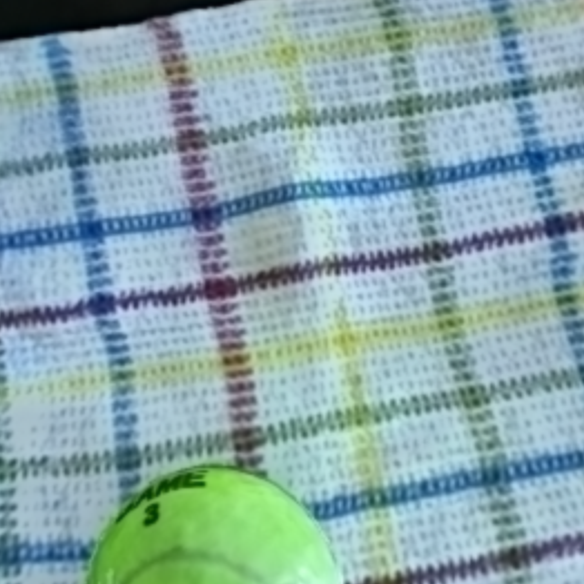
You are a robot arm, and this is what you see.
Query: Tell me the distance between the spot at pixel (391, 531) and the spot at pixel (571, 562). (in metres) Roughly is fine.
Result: 0.06 m.
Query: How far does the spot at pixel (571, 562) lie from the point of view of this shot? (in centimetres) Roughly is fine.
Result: 16 cm.
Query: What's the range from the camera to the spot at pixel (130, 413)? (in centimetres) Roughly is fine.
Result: 14 cm.
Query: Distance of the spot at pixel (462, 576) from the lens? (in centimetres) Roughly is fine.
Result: 15 cm.
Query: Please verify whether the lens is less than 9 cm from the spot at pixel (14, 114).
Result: Nope.
